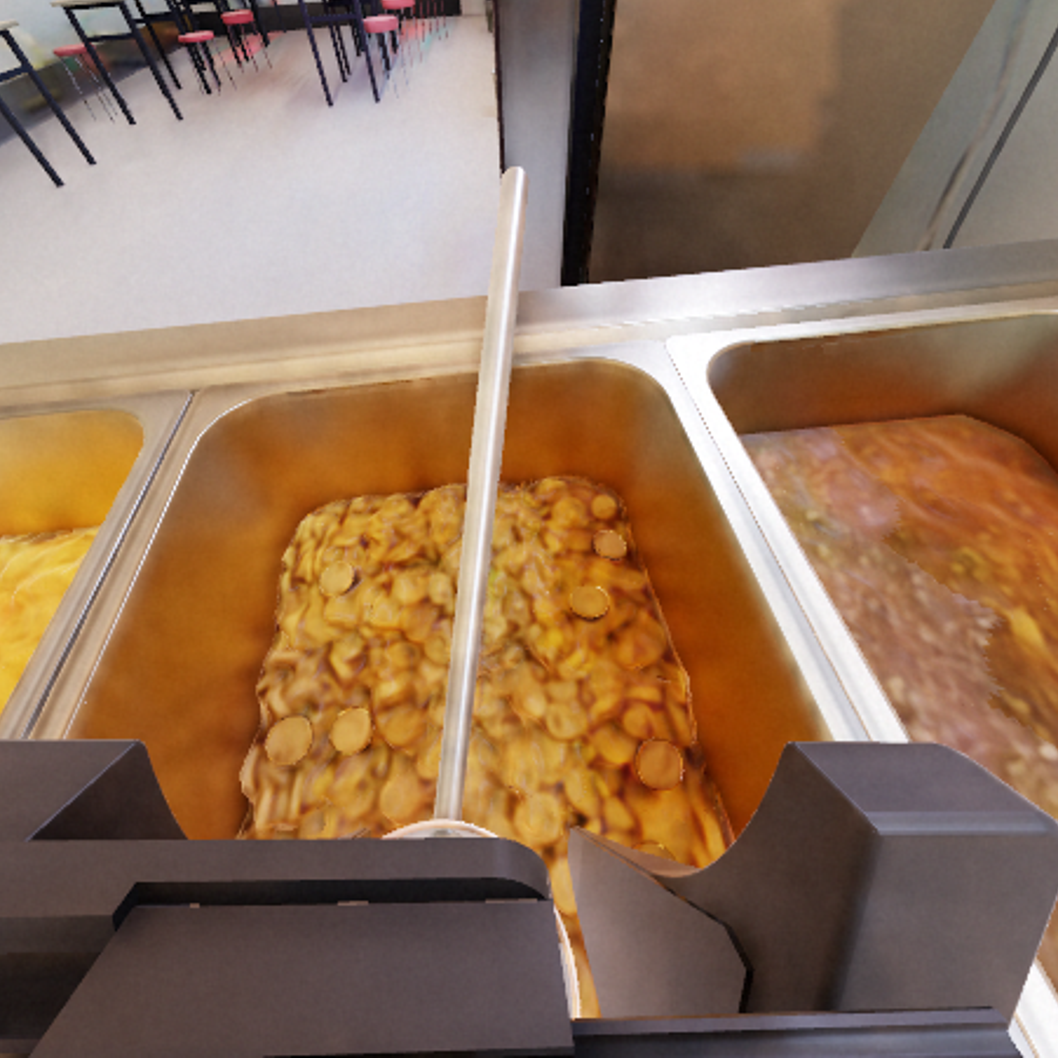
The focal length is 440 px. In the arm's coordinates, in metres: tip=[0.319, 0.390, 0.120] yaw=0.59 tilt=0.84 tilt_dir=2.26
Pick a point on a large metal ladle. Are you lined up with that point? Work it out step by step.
Large metal ladle: at (493, 341)
Going straight down, the gripper lands at: (502, 830)
Error right in the picture: about 0.004 m
Error up in the picture: about 0.256 m
Picture right, in the arm's axes = (cos(yaw), sin(yaw)) = (cos(0.59), sin(0.59)) = (0.831, 0.556)
Picture up, in the arm's axes = (-sin(yaw), cos(yaw)) = (-0.556, 0.831)
Move = error right * picture right + error up * picture up = 0.004 * (0.831, 0.556) + 0.256 * (-0.556, 0.831) = (-0.139, 0.215) m
New position = tip + move = (0.319, 0.390) + (-0.139, 0.215) = (0.180, 0.605) m
Length of the move = sqrt((-0.139)^2 + 0.215^2) = 0.256 m
Lined up (within 0.02 m)? 0.256 >= 0.02, so no
